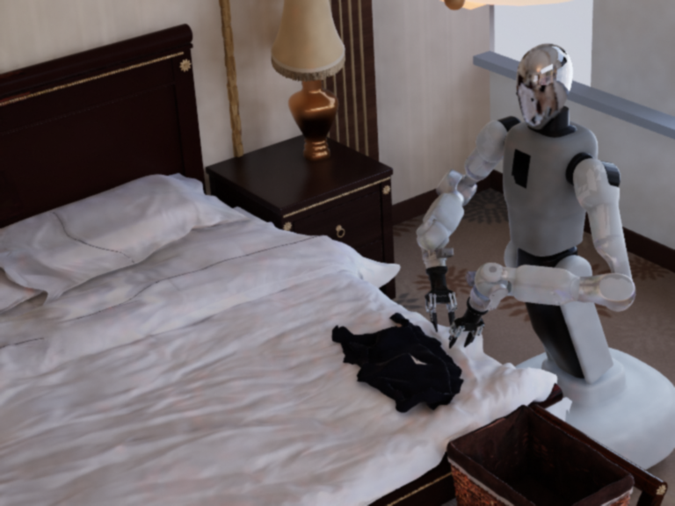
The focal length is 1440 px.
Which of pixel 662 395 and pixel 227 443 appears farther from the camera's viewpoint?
pixel 662 395

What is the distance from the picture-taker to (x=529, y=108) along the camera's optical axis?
416.8cm

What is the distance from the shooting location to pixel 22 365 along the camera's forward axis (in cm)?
441.5

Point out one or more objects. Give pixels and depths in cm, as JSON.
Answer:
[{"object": "bedside lamp", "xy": [302, 59], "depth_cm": 541.5}]

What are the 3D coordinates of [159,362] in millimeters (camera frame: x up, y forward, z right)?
(-336, 4416, -547)

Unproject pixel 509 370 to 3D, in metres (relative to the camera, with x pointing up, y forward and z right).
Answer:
(-0.345, 4.223, 0.505)

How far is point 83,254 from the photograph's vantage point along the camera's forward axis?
5.020 metres

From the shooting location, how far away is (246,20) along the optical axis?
18.605 feet

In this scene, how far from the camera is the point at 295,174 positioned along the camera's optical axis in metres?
5.659

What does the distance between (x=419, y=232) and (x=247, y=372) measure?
26.92 inches

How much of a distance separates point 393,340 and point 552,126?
0.811m

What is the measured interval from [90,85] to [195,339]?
125.7cm

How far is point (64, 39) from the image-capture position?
5.220 metres

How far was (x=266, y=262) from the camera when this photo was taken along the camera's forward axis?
4.796m

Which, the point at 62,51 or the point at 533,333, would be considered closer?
the point at 62,51

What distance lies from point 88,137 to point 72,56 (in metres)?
0.322

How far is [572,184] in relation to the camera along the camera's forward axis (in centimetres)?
420.1

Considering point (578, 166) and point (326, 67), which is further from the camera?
point (326, 67)
